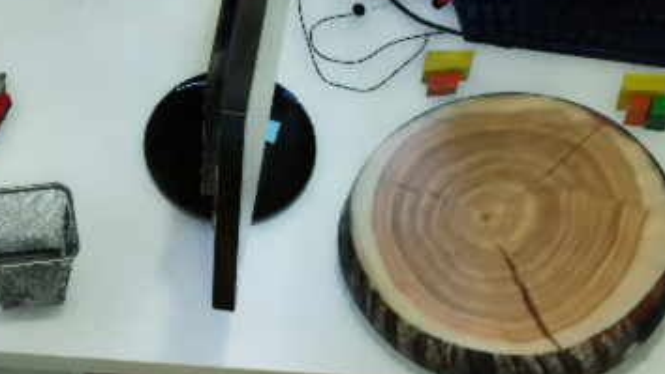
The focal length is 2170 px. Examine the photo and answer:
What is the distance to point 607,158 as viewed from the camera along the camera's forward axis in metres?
2.375

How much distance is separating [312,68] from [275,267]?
279 mm

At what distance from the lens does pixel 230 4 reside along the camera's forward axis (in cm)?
207.7

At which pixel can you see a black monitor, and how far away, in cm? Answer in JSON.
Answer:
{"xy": [250, 124], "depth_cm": 200.0}

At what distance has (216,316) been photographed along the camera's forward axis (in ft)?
7.547

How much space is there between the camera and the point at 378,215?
231.7 cm

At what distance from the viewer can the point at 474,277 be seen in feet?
7.440

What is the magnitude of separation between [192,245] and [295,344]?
0.541 feet

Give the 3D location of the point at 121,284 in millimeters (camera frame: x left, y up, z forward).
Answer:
(226, -104, 2313)

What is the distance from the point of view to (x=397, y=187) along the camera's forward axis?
91.97 inches

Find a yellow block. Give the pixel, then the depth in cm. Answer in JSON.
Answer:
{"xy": [448, 57], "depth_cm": 249.5}

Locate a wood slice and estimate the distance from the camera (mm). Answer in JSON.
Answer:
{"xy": [446, 215], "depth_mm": 2316}

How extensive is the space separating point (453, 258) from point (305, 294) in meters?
0.167

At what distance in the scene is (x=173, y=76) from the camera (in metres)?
2.481

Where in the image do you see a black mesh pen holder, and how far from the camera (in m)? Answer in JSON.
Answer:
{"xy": [21, 288], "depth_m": 2.297}

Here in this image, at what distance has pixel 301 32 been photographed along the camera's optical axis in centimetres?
253.3

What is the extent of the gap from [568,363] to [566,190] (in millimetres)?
213

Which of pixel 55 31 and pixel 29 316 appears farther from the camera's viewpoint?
pixel 55 31

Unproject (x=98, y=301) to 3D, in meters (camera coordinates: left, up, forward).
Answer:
(0.248, -0.122, 2.298)
